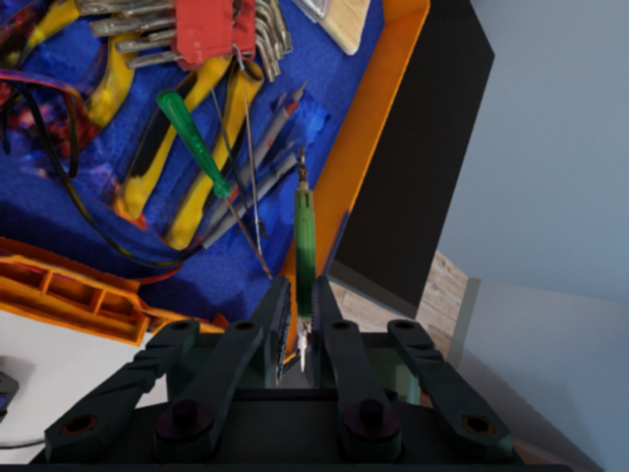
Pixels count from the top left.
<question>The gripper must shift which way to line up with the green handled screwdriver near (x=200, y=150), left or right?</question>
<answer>left</answer>
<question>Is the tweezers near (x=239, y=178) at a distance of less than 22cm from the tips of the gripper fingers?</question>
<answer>yes</answer>
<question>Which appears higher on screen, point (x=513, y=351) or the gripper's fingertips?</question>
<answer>the gripper's fingertips</answer>
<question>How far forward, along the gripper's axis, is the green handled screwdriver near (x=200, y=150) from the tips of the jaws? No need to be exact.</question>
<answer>0.04m</answer>
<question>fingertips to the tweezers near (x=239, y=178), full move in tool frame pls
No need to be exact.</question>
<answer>0.04m left, 0.06m up, 0.07m forward</answer>
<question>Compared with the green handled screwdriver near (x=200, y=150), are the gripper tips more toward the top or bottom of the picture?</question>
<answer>bottom</answer>
